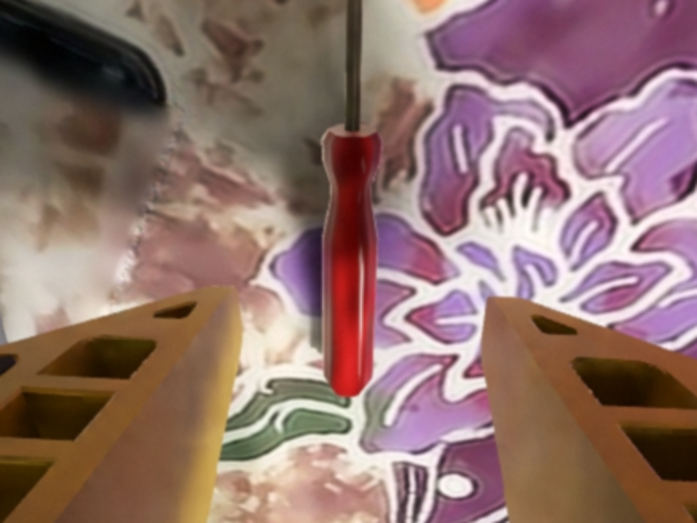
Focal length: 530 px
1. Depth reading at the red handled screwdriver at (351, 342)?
114 mm
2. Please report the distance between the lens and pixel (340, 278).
106 mm
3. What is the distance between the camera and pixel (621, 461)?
56 mm
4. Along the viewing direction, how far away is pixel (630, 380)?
76 mm
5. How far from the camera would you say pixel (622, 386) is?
77 mm
